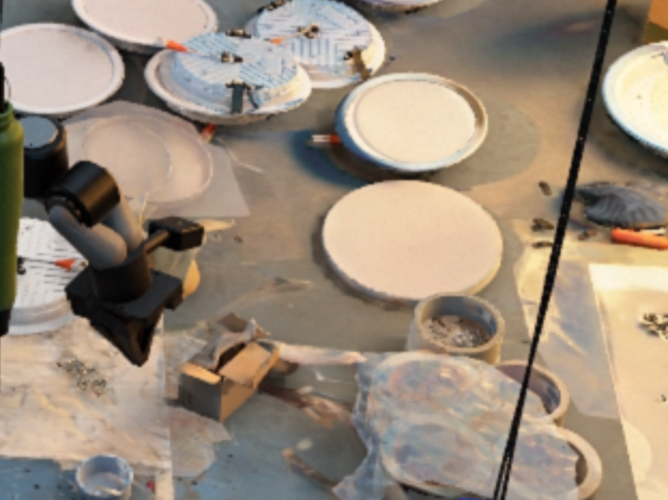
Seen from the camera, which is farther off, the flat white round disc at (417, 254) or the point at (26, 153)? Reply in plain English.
The farther one is the flat white round disc at (417, 254).

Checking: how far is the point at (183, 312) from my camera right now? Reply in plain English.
Approximately 7.6 ft.

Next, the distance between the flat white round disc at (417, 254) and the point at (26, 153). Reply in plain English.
About 1.7 ft.

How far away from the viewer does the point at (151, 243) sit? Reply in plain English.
Close to 7.1 ft.

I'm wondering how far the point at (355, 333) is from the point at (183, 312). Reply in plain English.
The distance is about 0.6 ft.

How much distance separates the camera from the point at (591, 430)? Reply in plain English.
7.4 ft, roughly.

